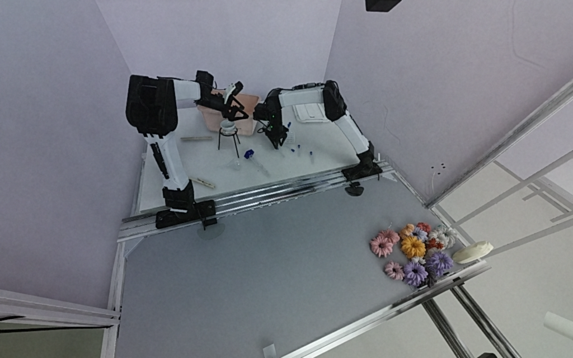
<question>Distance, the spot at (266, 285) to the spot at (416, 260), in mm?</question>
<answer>514 mm</answer>
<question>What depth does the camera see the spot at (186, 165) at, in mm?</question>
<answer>904 mm</answer>
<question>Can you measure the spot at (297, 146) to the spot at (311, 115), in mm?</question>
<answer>333 mm</answer>
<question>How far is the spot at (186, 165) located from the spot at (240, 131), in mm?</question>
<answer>327 mm</answer>
